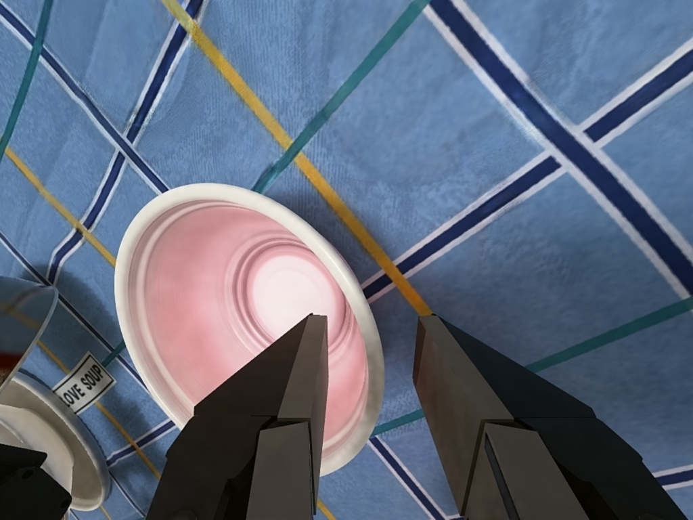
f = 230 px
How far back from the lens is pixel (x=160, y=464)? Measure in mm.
approx. 229 millimetres
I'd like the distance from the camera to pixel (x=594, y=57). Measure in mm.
approx. 81 millimetres
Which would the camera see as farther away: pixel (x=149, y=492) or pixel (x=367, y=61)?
pixel (x=149, y=492)
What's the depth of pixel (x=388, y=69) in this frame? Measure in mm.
approx. 98 millimetres
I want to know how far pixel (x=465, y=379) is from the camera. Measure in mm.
approx. 50 millimetres
